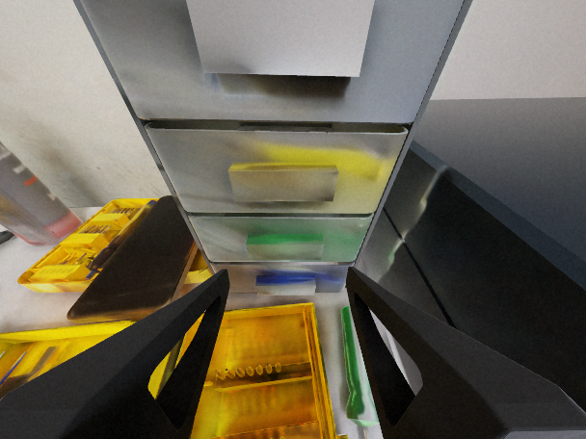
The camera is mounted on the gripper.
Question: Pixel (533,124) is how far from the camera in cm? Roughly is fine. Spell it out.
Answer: fifteen centimetres

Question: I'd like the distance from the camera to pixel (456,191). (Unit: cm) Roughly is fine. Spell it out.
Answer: nine centimetres

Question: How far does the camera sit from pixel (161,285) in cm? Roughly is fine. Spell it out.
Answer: sixteen centimetres

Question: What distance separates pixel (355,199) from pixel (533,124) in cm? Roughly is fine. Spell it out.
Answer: nineteen centimetres

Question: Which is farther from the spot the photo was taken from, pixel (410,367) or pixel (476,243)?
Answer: pixel (410,367)

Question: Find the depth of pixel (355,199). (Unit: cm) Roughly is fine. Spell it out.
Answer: eleven centimetres

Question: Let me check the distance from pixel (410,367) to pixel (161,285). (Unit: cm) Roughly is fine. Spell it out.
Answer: twenty-one centimetres

